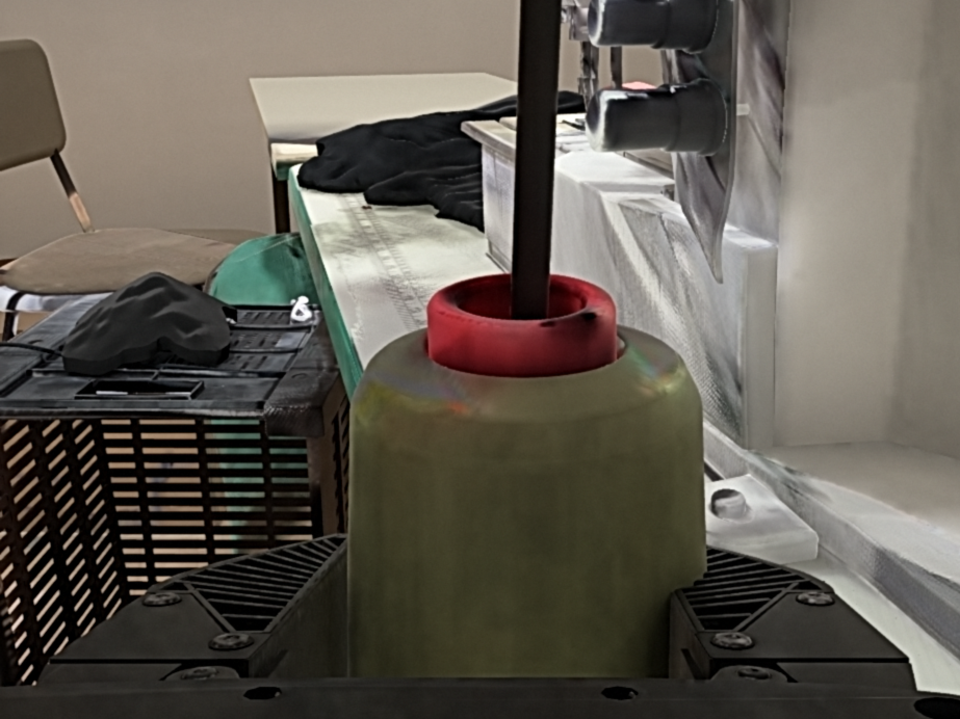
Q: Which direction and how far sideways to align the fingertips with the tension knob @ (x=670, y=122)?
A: 46 millimeters to the right
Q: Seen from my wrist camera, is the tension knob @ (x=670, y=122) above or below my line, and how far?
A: 119 millimeters up
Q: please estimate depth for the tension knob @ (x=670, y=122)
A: approx. 315 millimeters
